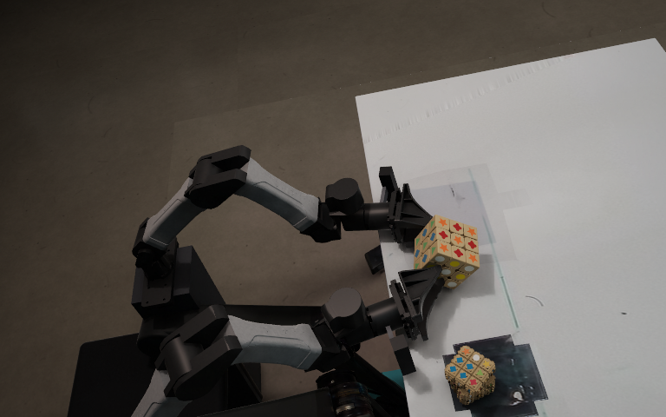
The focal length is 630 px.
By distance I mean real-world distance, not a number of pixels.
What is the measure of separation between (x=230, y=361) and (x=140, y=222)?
5.621 ft

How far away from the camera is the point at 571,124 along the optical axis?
1.431m

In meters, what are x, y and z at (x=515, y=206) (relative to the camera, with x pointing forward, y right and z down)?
(1.311, 0.381, -0.005)

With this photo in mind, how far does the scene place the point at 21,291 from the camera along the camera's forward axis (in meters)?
2.411

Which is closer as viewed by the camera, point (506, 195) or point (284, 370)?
point (506, 195)

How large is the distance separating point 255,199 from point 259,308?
358 millimetres

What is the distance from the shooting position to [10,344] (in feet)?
7.408

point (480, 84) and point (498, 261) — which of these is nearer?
point (498, 261)

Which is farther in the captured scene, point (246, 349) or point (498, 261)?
point (498, 261)

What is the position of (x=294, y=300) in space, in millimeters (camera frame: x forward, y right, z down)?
(2167, -133, 315)

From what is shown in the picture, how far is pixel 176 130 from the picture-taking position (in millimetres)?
2867

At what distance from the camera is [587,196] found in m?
1.295

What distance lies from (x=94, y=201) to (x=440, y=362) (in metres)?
1.973

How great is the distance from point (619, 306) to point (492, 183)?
367mm

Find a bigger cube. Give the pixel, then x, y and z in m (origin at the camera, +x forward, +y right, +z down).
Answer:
[455,254], at (1.137, 0.222, 0.084)

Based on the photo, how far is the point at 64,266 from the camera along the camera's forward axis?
245.5 cm

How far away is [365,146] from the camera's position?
1503mm

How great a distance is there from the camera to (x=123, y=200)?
8.645 ft
